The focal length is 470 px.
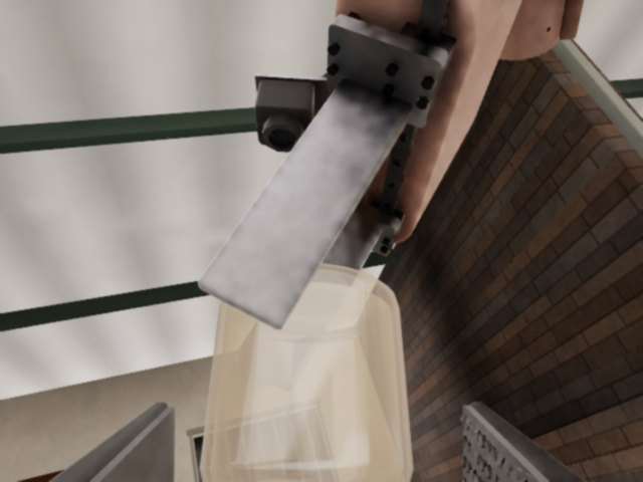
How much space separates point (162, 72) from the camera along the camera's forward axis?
6.097 ft

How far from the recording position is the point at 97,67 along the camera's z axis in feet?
5.80

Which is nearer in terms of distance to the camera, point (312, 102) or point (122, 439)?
point (122, 439)

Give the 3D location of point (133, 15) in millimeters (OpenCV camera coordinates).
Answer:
(-654, -783, 1643)

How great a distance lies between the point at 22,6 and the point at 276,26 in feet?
2.79

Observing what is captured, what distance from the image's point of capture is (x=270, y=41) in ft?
6.14

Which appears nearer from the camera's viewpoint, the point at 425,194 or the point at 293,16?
the point at 425,194

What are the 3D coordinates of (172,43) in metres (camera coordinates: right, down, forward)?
(-0.558, -0.738, 1.768)

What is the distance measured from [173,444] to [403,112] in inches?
4.82

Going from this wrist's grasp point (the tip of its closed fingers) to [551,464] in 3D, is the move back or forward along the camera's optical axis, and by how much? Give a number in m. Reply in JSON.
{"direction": "back", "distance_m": 0.042}

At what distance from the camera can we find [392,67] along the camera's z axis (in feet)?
0.48

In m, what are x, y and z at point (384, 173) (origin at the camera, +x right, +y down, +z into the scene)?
(0.028, -0.030, 0.212)

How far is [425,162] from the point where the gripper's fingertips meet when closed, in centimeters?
11.6

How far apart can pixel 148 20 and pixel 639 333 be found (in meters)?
2.10

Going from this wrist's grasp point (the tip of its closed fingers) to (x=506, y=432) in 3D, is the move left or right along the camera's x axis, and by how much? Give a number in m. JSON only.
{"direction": "right", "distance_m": 0.045}

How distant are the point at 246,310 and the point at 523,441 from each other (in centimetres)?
7.3

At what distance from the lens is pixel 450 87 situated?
160mm

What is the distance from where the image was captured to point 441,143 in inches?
7.22

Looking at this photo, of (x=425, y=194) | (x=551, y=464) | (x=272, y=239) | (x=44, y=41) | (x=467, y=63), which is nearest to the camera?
(x=551, y=464)

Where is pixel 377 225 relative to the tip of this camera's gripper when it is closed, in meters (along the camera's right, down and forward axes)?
(0.026, -0.067, 0.079)

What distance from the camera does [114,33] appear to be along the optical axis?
1.68m

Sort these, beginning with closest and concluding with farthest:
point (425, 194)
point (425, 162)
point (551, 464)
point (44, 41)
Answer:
point (551, 464) → point (425, 162) → point (425, 194) → point (44, 41)

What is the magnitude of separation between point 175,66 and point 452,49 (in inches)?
75.50

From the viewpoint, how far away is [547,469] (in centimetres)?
9.3

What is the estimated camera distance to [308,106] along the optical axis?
195mm

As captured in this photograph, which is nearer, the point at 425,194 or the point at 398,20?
the point at 398,20

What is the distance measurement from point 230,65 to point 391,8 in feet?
6.29
